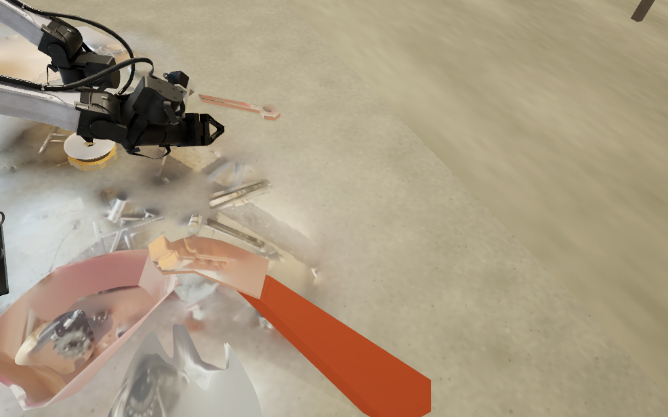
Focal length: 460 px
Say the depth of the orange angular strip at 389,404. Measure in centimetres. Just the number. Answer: 86
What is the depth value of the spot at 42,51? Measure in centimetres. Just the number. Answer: 101
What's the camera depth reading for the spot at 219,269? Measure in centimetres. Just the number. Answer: 92
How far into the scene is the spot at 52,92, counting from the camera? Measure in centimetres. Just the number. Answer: 74
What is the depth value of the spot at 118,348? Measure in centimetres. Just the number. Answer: 88
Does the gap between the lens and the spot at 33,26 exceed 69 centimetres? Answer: Yes.
